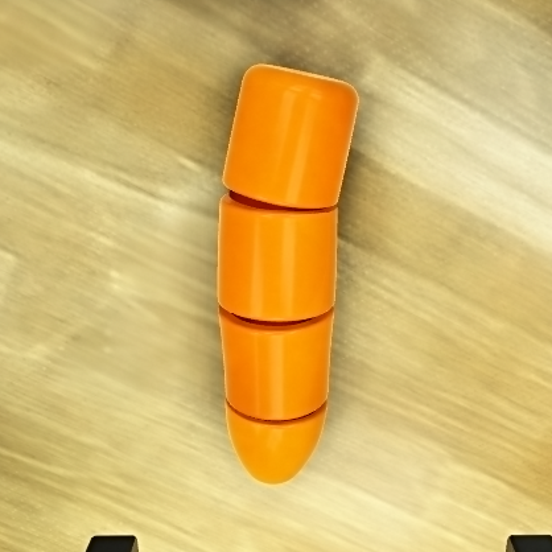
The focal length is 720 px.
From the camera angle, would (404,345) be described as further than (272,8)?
Yes

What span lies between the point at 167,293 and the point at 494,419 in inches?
4.76

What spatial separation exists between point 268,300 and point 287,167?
0.037m

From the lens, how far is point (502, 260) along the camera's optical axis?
23.0cm

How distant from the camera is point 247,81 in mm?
191

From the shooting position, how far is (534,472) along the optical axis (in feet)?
0.844

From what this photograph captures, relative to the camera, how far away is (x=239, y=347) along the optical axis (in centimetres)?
21.0

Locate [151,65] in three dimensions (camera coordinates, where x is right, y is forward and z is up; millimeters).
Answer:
(-37, 213, 62)

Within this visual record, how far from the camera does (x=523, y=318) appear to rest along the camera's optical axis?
0.777ft

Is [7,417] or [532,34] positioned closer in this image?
[532,34]

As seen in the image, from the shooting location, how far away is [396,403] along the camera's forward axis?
249 millimetres

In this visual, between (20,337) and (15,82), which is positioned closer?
(15,82)

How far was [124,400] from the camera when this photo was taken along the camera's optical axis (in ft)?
0.828

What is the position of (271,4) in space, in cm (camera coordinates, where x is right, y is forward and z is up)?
(-0.1, 20.6, 7.8)

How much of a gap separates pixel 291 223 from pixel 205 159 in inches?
1.74

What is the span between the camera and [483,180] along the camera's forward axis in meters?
0.221

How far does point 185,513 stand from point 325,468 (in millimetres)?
55
